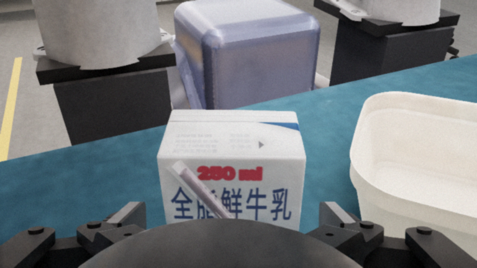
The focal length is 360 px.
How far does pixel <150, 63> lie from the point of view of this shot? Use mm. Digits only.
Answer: 483
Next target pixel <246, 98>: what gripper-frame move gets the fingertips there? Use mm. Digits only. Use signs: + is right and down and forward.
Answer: +16, -74, +418
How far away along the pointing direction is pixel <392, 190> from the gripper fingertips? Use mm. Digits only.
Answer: 98
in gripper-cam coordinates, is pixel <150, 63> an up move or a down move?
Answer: up
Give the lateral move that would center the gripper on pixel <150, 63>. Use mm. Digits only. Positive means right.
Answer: -114
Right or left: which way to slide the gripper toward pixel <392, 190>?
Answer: right
